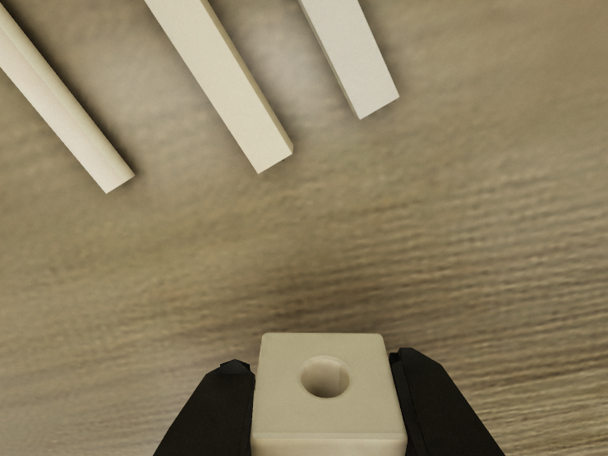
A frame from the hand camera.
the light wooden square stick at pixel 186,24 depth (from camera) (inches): 2.9
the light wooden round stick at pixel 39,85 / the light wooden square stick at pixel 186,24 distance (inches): 1.5
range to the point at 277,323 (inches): 4.6
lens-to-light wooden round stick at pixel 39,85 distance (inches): 3.2
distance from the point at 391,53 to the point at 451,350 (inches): 3.7
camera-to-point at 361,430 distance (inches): 2.6
